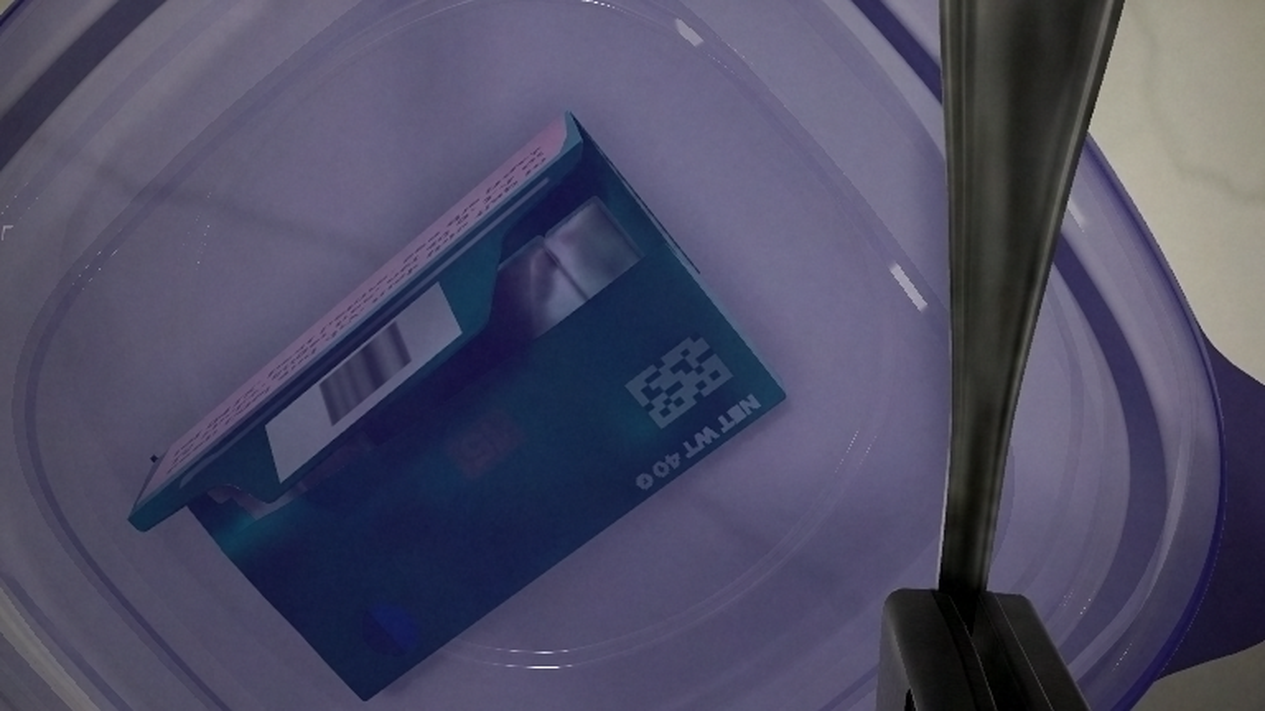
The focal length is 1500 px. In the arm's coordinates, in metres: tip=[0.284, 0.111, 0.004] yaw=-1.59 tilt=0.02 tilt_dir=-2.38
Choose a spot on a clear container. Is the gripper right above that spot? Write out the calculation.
Clear container: pixel (27, 642)
Where the gripper would land: (889, 525)
Gap right in the picture ~ -0.120 m
Gap up in the picture ~ -0.027 m
Picture right, in the arm's axes = (cos(yaw), sin(yaw)) = (cos(-1.59), sin(-1.59)) = (-0.019, -1.000)
Picture up, in the arm's axes = (-sin(yaw), cos(yaw)) = (1.000, -0.019)
Move = gap right * picture right + gap up * picture up = -0.120 * (-0.019, -1.000) + (-0.027) * (1.000, -0.019) = (-0.025, 0.121) m
New position = tip + move = (0.284, 0.111) + (-0.025, 0.121) = (0.259, 0.232) m
Distance to move = sqrt((-0.025)**2 + 0.121**2) = 0.124 m
Lined up (within 0.02 m)? 0.124 >= 0.02, so no
